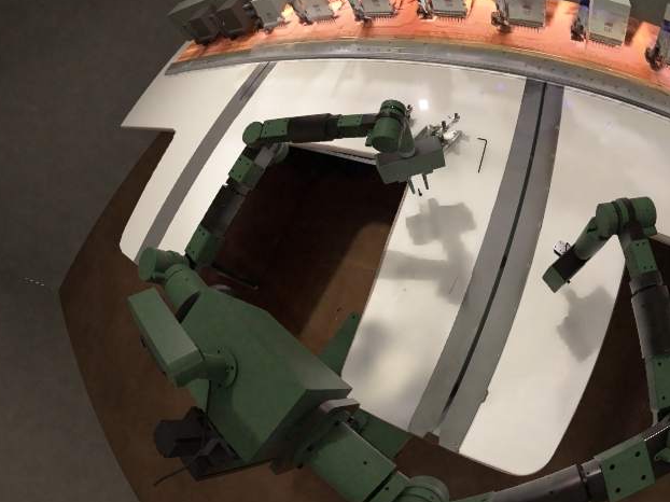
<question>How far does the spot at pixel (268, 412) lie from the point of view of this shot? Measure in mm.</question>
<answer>The estimated depth of the spot at pixel (268, 412) from the camera is 452 mm.</answer>
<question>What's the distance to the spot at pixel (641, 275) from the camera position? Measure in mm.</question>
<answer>The camera sees the spot at pixel (641, 275) at a depth of 329 mm.</answer>
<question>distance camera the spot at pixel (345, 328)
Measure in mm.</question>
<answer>In camera coordinates, the spot at pixel (345, 328) has a depth of 1409 mm.</answer>
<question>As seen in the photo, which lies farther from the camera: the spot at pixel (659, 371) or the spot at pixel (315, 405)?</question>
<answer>Between the spot at pixel (315, 405) and the spot at pixel (659, 371), the one that lies farther from the camera is the spot at pixel (315, 405).</answer>
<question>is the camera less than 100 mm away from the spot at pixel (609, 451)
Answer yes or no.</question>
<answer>No.</answer>
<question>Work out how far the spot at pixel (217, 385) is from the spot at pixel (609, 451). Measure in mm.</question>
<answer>A straight line from the spot at pixel (217, 385) to the spot at pixel (609, 451) would be 567 mm long.</answer>
